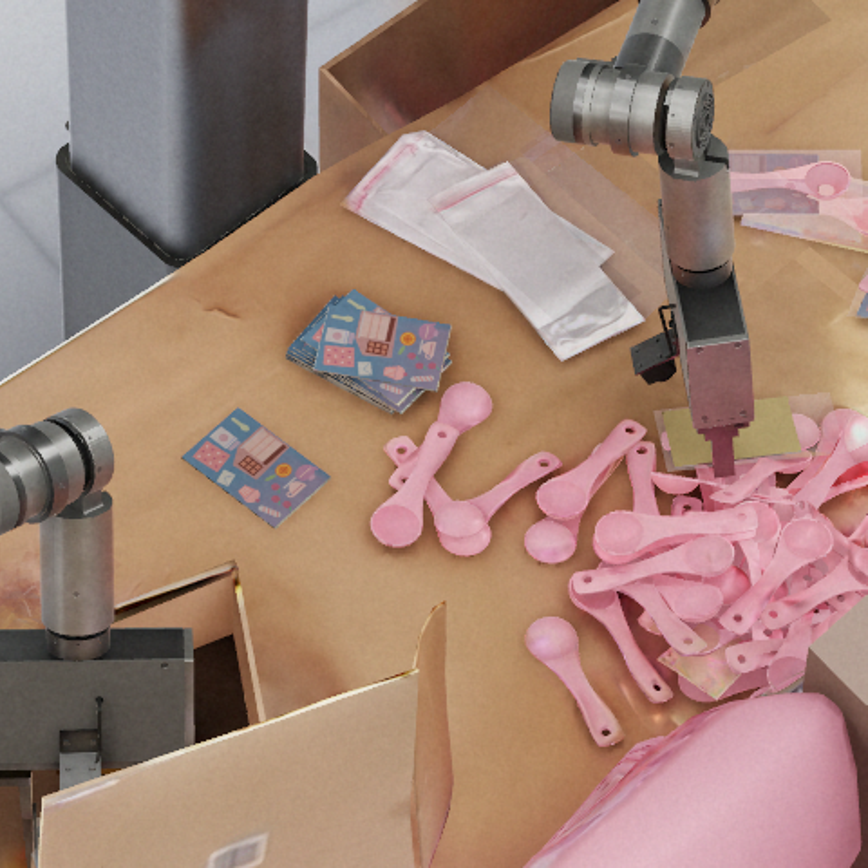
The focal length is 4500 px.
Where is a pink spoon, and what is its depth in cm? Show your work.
Location: (711, 556)
Edges: (573, 575), (733, 552)
Size in pixels = √((733 - 573)² + (575 - 552)²) = 162 px
True size ≈ 11.4 cm
Depth = focal length × true size / size in pixels = 4500 × 11.4 / 162 = 316.7 cm
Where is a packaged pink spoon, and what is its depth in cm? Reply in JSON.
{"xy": [830, 234], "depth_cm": 338.4}
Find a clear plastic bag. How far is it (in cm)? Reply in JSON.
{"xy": [518, 241], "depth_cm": 337.3}
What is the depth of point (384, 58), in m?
4.174
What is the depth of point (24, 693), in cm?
294.9
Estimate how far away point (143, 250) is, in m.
3.578
